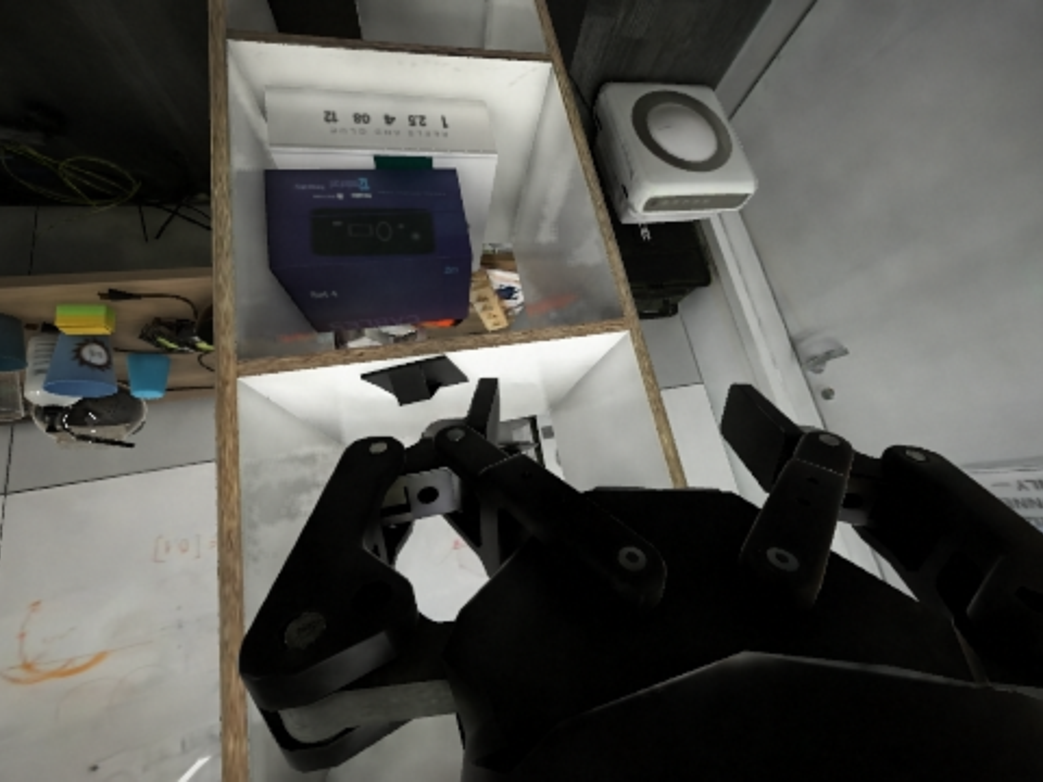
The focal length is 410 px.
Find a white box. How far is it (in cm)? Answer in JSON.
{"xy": [392, 131], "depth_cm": 40.1}
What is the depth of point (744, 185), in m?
1.243
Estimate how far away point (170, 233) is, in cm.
136.1
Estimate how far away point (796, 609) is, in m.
0.065
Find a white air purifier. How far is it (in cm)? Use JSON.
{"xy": [657, 177], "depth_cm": 117.1}
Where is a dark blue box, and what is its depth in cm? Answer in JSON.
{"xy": [361, 250], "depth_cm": 38.1}
